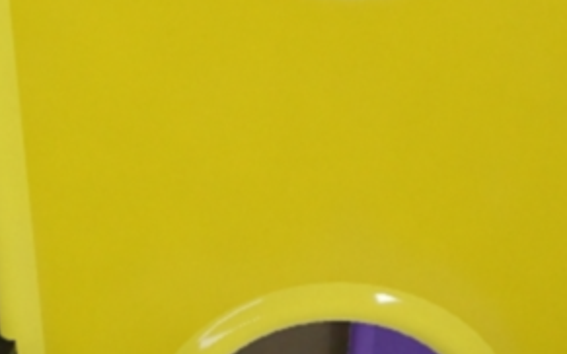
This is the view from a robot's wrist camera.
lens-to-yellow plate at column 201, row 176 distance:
62 millimeters
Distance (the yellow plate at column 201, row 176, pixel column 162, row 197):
3 millimeters
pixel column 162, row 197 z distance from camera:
62 millimeters
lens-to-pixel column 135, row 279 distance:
65 millimeters
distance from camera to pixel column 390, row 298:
67 millimeters
